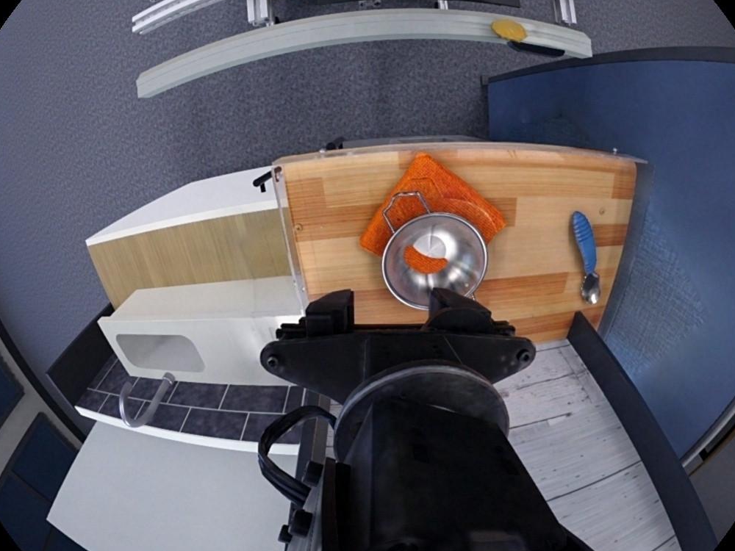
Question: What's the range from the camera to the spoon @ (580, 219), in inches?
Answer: 10.4

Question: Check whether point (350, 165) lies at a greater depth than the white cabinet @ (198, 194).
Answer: No

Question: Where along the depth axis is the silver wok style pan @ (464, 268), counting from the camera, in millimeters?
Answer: 286

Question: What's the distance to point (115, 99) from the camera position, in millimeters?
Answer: 661

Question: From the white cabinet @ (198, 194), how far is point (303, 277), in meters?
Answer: 0.414

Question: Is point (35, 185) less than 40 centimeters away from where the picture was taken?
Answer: No

